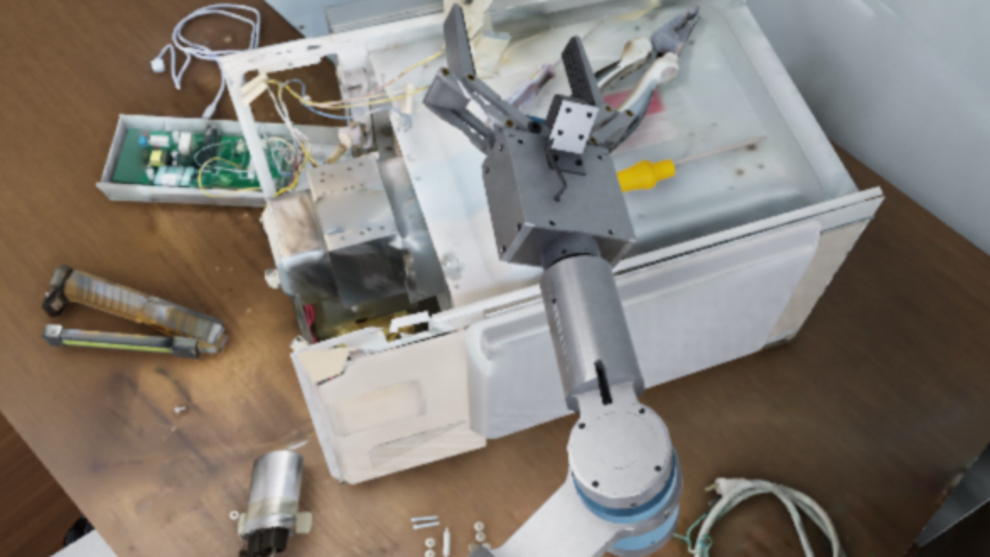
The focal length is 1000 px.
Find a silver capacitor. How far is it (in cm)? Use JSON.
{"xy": [267, 529], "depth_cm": 90.8}
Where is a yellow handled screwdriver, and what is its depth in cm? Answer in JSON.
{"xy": [663, 169], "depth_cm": 83.0}
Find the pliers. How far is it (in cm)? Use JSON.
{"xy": [636, 56], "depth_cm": 89.2}
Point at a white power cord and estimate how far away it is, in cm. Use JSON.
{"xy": [736, 490], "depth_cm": 97.7}
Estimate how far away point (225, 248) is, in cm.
109.9
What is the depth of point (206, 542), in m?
0.935
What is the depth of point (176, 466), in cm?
97.0
